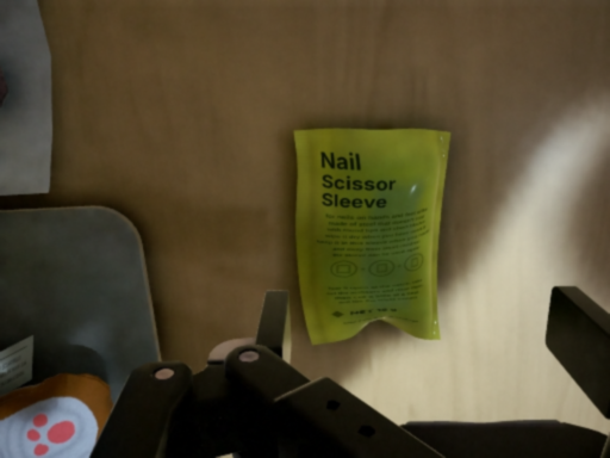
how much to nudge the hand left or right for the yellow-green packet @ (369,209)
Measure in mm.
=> The arm's lateral step to align the jaws with the yellow-green packet @ (369,209) is 11 mm left.
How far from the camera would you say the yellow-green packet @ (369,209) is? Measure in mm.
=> In camera coordinates, the yellow-green packet @ (369,209) has a depth of 205 mm.
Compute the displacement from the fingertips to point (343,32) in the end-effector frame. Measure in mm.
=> Reaching point (343,32) means the fingers travel 22 mm left, 91 mm up and 61 mm forward.
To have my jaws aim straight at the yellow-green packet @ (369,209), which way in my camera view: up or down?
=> Aiming the end effector at the yellow-green packet @ (369,209) requires, in the camera image, a move up.
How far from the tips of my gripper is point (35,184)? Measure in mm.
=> The distance from the fingertips to point (35,184) is 163 mm.
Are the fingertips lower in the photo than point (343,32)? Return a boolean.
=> True.
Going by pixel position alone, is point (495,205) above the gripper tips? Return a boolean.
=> True.
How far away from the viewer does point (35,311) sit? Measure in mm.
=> The camera is separated from point (35,311) by 235 mm.
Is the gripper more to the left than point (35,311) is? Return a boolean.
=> False
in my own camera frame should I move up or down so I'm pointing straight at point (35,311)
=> From the wrist cam's viewpoint, getting the tool on point (35,311) means going down.
